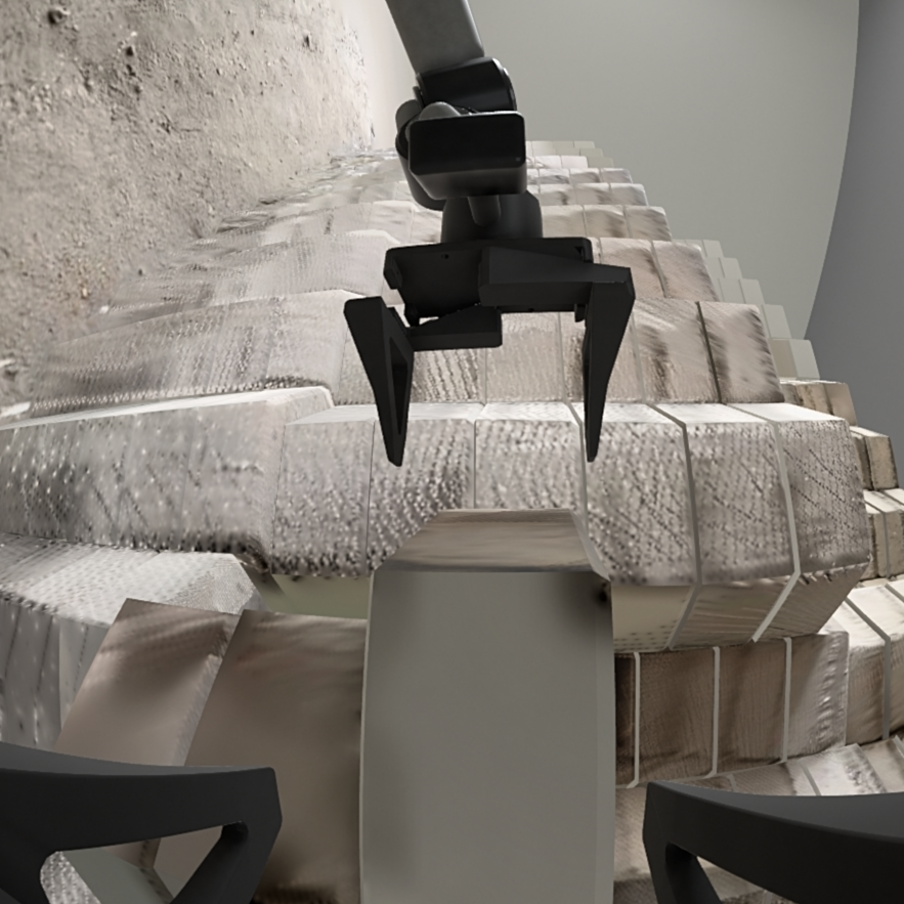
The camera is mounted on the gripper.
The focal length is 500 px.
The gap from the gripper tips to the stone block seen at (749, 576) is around 287 millimetres.
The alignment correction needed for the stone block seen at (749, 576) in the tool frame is 175 millimetres to the right and 21 millimetres up.
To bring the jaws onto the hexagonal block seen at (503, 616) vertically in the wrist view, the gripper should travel 31 millimetres up.
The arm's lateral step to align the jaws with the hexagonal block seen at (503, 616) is 9 millimetres to the right.
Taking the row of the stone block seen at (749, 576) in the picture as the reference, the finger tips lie below it.
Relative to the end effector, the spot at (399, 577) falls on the left.
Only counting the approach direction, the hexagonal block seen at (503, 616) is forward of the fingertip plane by 55 millimetres.
